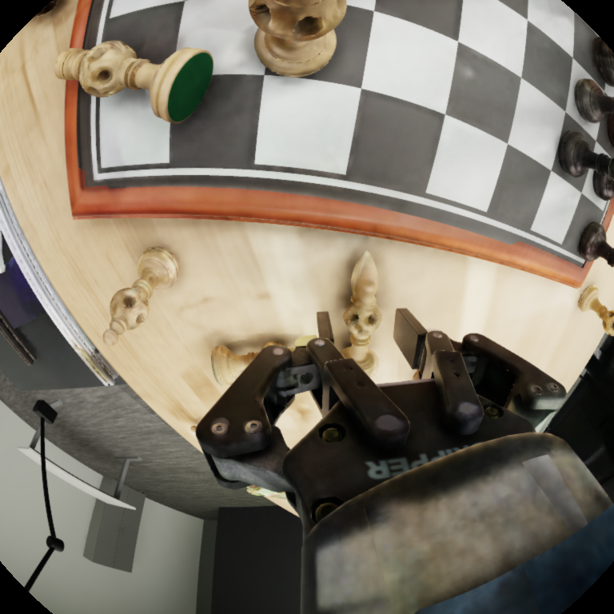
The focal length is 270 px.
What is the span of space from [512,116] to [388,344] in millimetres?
173

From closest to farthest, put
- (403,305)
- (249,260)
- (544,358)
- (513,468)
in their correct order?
(513,468) → (249,260) → (403,305) → (544,358)

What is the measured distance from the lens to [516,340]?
20.8 cm

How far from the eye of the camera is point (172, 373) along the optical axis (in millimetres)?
216

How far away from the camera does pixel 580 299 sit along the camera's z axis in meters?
0.18

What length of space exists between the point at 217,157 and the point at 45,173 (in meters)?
0.13

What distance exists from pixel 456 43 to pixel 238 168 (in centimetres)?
11.6

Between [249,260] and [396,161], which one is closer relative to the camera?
[396,161]

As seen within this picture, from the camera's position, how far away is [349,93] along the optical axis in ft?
0.29

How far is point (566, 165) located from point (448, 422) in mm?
154

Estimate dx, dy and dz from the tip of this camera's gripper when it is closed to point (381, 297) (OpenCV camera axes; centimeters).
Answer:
(1.5, -1.6, 0.5)

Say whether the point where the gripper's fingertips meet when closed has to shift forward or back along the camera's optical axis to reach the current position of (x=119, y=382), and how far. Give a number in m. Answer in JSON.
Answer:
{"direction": "forward", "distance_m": 0.274}

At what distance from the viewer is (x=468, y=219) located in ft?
0.40

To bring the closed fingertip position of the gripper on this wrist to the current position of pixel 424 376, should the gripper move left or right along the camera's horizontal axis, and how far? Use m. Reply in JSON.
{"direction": "right", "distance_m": 0.020}

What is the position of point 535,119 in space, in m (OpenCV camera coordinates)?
(0.119, -0.097, 0.083)

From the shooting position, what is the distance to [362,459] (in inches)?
2.50

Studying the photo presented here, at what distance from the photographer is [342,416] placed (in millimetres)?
80

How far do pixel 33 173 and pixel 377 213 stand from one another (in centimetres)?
22.1

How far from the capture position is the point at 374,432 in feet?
0.21

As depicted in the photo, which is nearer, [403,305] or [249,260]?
[249,260]

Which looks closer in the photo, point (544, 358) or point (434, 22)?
point (434, 22)

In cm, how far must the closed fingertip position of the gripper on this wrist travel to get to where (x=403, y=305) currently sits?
3.5

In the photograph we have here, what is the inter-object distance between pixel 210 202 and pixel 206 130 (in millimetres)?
34

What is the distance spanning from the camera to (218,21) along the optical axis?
63 mm

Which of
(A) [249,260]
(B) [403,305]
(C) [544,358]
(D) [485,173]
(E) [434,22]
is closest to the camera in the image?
(E) [434,22]

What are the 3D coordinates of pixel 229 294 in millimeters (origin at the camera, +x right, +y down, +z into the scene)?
(-49, -8, 169)

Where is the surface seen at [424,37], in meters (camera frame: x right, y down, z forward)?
(0.050, -0.114, 0.068)
